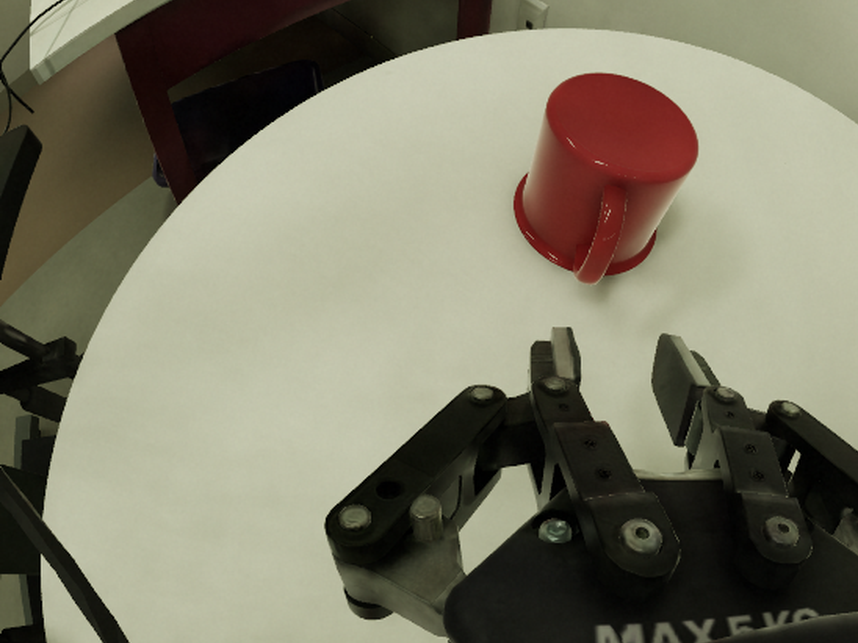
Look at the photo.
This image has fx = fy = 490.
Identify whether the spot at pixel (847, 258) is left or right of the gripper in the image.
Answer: right
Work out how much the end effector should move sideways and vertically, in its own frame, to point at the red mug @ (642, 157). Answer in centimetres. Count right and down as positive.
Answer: [2, -6]
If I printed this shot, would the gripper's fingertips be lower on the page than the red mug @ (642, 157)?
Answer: yes
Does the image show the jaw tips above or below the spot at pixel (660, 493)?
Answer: above
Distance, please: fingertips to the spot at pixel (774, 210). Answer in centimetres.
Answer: 25
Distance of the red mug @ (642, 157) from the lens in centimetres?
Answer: 21
